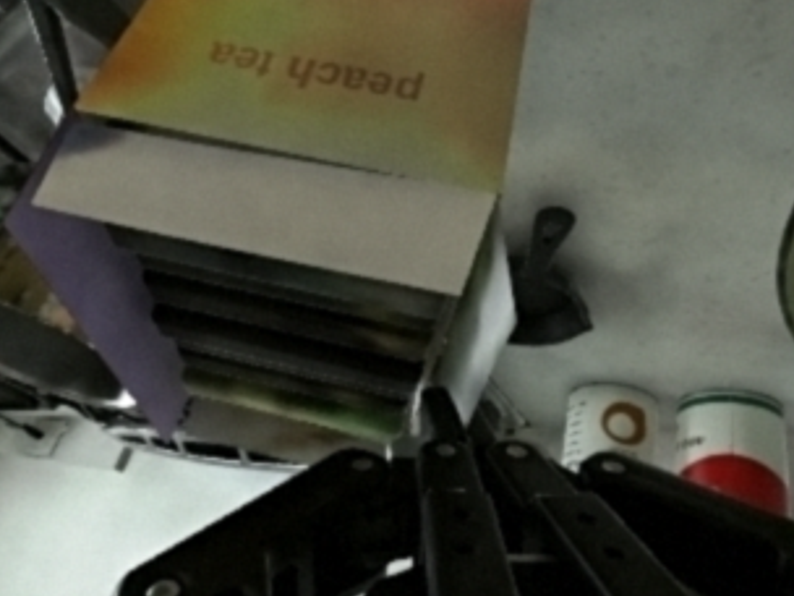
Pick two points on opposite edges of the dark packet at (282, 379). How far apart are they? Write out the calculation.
Real size ~ 7.8 cm
Edges: (180, 356), (407, 408)
Apparent size = sqrt((407 - 180)**2 + (408 - 356)**2) = 233 px
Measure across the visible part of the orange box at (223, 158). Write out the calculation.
Real size ~ 9.1 cm
Edges: (47, 147), (503, 178)
Apparent size = sqrt((503 - 47)**2 + (178 - 147)**2) = 457 px
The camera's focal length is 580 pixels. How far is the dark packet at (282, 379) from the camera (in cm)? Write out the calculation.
Depth = focal length * real size / apparent size = 580 * 7.8 / 233 = 19.4 cm
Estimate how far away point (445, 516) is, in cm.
9.5
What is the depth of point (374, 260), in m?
0.101
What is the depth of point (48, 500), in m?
1.194
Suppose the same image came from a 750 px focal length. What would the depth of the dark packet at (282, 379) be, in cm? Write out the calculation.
Depth = focal length * real size / apparent size = 750 * 7.8 / 233 = 25.1 cm
